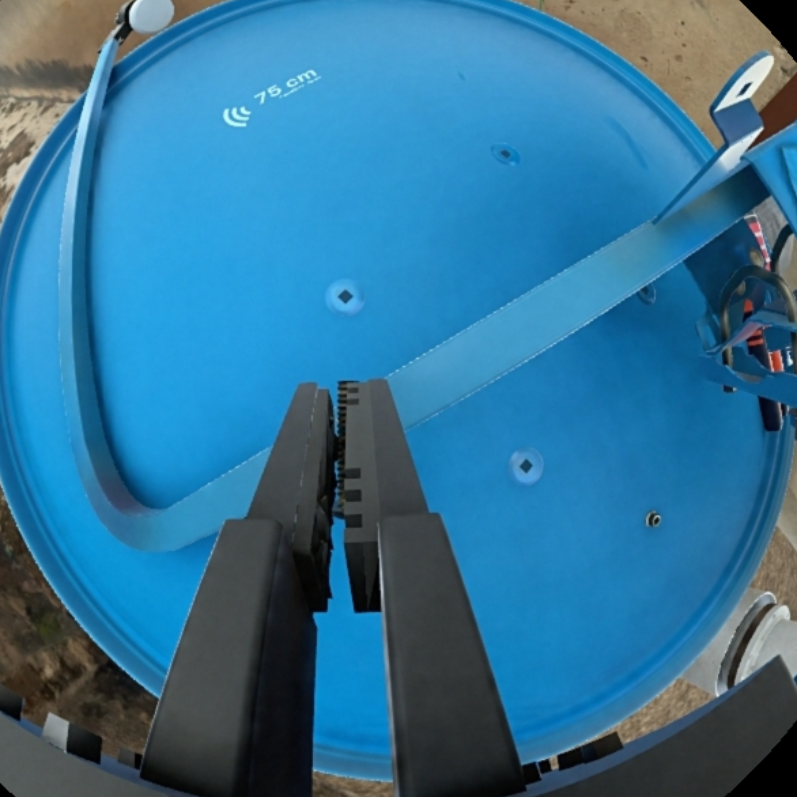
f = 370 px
Q1. Are my finger tips less than 490 mm off from the metal mounting bracket at [728, 246]?
A) Yes B) No
A1. A)

